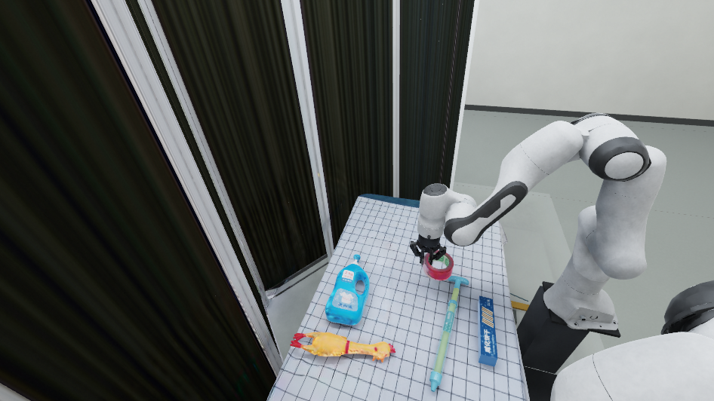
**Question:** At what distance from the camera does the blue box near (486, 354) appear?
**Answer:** 34.7 inches

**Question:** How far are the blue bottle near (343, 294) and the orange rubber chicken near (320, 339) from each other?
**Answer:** 6.8 inches

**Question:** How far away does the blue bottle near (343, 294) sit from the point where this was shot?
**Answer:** 41.8 inches

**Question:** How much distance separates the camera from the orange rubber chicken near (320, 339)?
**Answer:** 37.0 inches

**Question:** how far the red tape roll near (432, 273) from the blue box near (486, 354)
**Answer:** 11.4 inches

